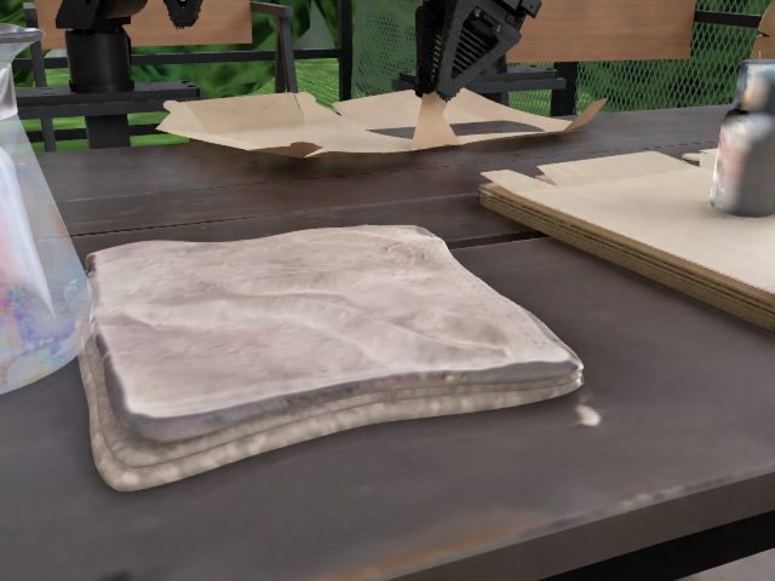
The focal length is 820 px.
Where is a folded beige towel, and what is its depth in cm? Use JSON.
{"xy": [242, 374], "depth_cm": 28.9}
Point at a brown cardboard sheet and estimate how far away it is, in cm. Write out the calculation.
Pixel: (248, 115)
Opposite edges: (156, 129), (593, 117)
Size in the image = √((593 − 156)² + (129 − 117)²) = 437 px
Physical size ≈ 41.0 cm
Depth = focal length × physical size / size in the image = 820 × 41.0 / 437 = 76.9 cm
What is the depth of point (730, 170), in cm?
47.0
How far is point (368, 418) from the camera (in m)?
0.29
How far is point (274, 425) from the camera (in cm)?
27.3
